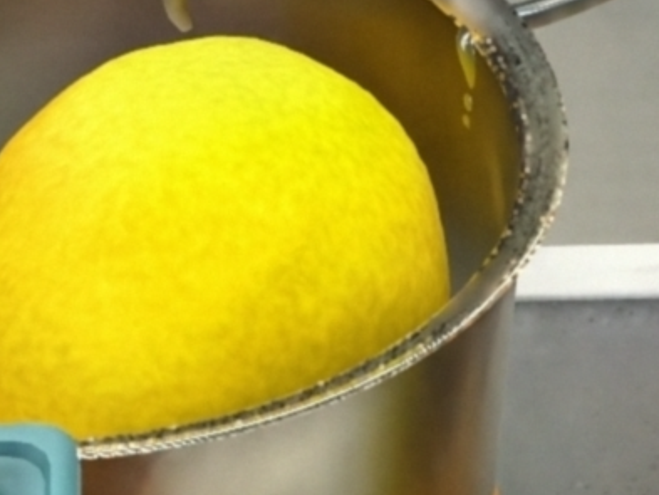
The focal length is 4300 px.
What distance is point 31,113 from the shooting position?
21.91 inches

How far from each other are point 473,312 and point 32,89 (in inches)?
4.49

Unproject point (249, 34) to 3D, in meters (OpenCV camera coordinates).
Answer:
(-0.010, -0.027, 0.541)

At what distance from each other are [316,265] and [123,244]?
0.072 feet

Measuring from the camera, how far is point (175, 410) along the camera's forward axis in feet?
1.582

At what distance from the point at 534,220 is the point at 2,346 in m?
0.062

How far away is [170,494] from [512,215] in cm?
5.5

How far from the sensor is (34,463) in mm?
338

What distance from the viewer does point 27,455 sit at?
33.8cm

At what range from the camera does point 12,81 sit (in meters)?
0.554

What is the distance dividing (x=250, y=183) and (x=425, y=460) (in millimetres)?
39

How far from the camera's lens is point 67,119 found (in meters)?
0.500

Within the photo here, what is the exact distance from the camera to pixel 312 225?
486 mm

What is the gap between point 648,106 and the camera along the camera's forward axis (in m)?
1.550

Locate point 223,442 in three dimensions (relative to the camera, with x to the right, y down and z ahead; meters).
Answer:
(-0.011, 0.020, 0.446)

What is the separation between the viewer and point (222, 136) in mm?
490

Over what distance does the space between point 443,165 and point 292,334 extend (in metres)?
0.048

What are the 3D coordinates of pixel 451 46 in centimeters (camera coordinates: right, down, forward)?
(1.5, -2.4, 51.4)
